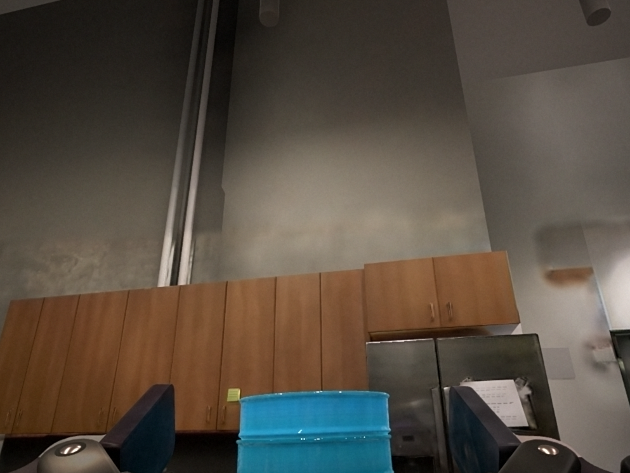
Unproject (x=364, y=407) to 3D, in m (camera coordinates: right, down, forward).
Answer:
(0.021, 0.075, 0.192)

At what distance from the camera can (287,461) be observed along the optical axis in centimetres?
17.8

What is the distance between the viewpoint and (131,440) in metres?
0.106

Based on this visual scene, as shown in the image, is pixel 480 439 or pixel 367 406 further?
pixel 367 406

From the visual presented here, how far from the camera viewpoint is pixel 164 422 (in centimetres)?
12.8

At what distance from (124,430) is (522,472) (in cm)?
8.8

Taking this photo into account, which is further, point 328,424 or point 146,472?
point 328,424

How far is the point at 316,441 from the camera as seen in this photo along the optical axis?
17.9 cm

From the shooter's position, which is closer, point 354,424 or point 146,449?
point 146,449

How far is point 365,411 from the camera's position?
0.191 meters

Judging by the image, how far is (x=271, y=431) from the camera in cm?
18.6

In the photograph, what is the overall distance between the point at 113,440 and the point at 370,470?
0.118 m

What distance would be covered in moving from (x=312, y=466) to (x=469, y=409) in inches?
3.32

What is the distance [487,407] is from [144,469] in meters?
0.091

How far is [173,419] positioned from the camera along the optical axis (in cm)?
13.7

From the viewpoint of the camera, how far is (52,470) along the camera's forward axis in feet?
0.281

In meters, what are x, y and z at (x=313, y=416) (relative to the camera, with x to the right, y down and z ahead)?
(-0.001, 0.075, 0.184)
